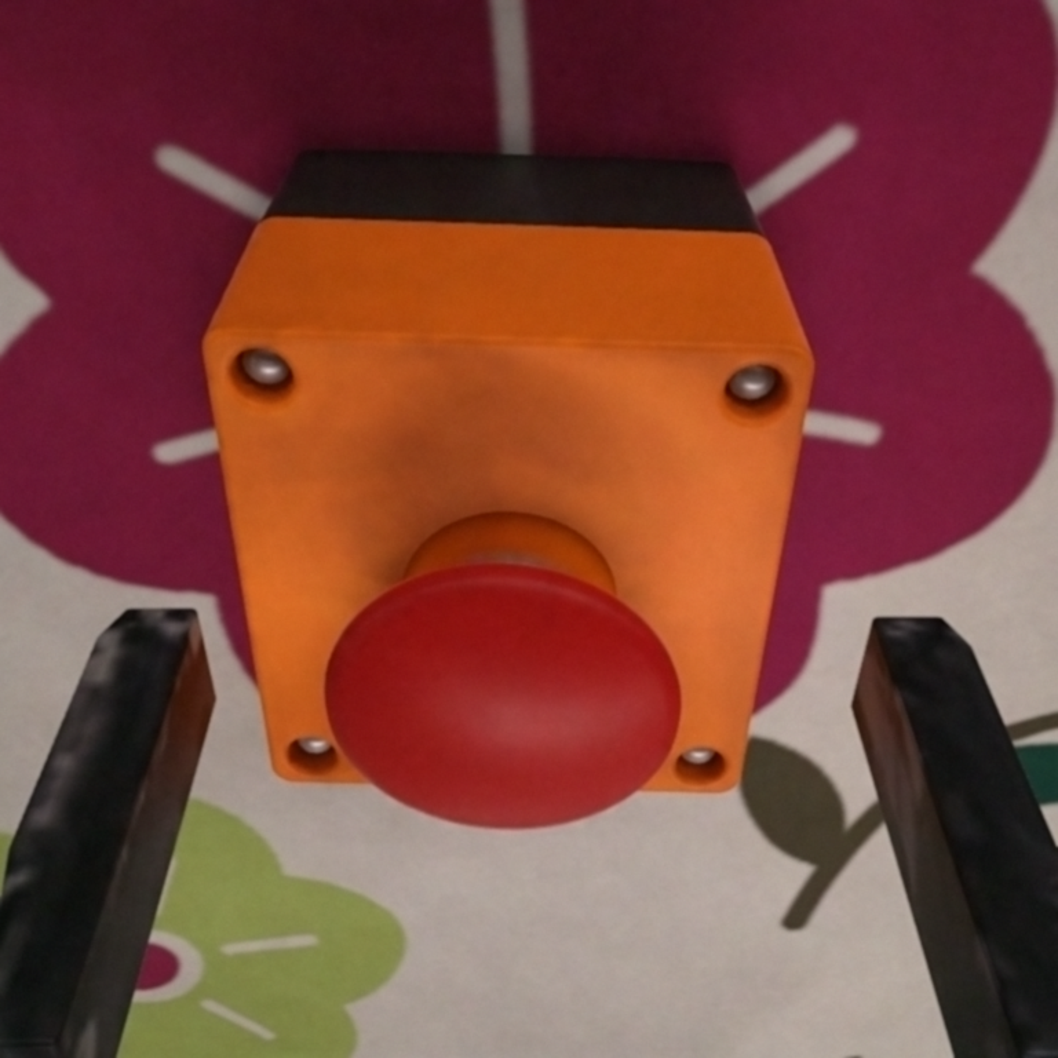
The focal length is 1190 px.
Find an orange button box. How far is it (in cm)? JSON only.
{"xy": [480, 593], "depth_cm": 13.0}
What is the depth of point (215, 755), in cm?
26.9
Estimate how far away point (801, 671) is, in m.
0.252
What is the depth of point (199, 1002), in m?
0.330
